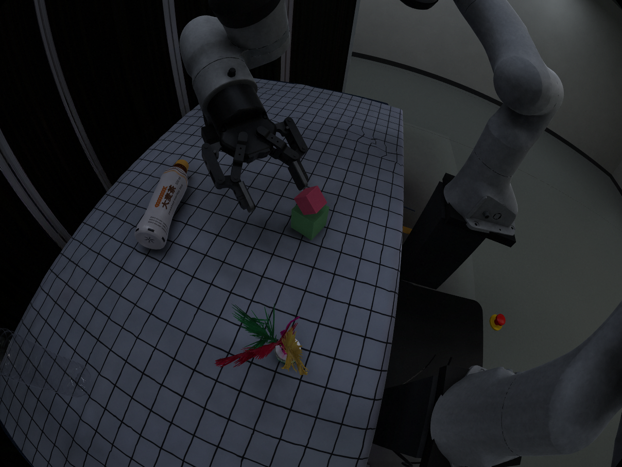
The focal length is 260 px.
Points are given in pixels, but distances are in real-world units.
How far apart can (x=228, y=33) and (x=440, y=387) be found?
2.034 ft

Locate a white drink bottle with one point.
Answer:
(160,218)

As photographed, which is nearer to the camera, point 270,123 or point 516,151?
point 270,123

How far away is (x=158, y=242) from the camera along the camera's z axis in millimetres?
429

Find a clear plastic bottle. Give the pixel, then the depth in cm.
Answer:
[71, 378], 23.2 cm

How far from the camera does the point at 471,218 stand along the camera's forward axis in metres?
0.538

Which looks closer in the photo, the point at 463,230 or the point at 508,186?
the point at 508,186

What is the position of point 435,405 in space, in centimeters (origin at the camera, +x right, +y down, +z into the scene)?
(18.7, 25.8, 30.8)

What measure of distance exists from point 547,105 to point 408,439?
1.980 feet

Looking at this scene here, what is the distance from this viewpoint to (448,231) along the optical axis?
59.5 centimetres

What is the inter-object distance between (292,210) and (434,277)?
53.2 centimetres

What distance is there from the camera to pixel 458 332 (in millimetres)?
902

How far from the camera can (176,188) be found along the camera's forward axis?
1.578 feet

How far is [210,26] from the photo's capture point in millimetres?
300

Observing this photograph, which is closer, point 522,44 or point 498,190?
point 522,44

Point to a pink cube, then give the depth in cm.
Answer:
(314, 202), 43.6 cm

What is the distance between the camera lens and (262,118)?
0.341 m

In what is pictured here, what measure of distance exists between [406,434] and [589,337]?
338 millimetres

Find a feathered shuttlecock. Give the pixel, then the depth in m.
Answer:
(291, 354), 0.221 m

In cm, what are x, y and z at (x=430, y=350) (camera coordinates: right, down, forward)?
(45.0, 43.8, 85.9)

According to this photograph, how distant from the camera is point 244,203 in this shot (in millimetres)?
318
